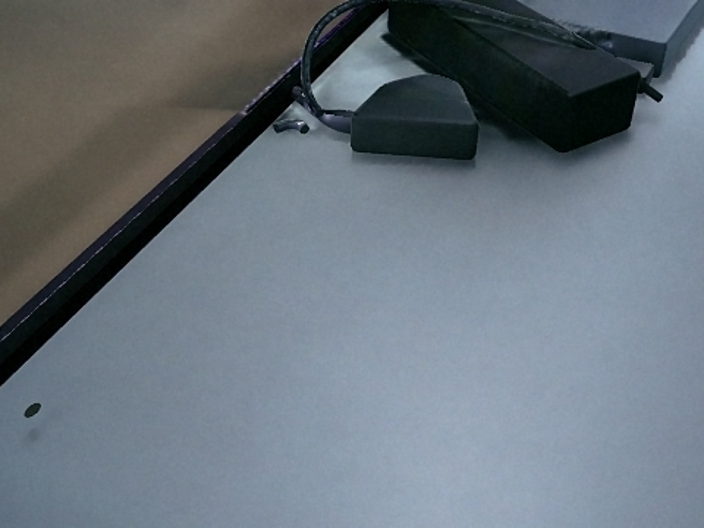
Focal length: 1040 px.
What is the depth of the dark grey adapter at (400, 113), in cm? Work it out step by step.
Actual size: about 7.6 cm
Endpoints: (355, 110), (476, 119)
Size in the image = sqrt((476 - 355)^2 + (119 - 110)^2) = 121 px
Distance from the camera = focal length * actual size / size in the image = 1040 * 7.6 / 121 = 65.3 cm
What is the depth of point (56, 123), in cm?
65.4
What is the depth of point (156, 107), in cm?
67.4
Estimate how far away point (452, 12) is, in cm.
72.8
